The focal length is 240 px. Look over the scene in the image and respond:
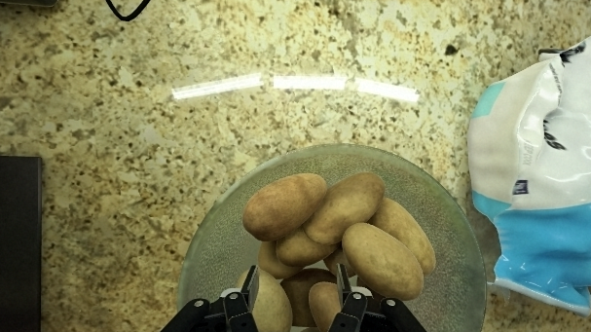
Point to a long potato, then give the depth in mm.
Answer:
(283,214), 213 mm

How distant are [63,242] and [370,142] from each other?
0.407 m

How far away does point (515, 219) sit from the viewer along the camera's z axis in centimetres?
26.7

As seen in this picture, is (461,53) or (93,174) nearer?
(93,174)

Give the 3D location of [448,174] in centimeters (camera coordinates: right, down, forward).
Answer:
(21.9, 1.3, 32.6)

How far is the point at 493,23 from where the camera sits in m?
0.331

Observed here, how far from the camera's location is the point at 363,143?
0.321 m

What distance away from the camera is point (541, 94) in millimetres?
250

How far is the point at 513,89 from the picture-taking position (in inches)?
11.09

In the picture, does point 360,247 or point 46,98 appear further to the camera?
point 46,98

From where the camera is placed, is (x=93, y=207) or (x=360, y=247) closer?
(x=360, y=247)

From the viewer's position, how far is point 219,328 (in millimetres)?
137

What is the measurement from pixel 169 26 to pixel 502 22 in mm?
457

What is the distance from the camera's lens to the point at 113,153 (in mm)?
307

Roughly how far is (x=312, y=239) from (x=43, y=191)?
330mm

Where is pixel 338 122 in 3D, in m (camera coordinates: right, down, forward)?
(0.060, -0.059, 0.320)

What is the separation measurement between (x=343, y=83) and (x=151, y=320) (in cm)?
39.6

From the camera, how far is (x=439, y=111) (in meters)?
0.326
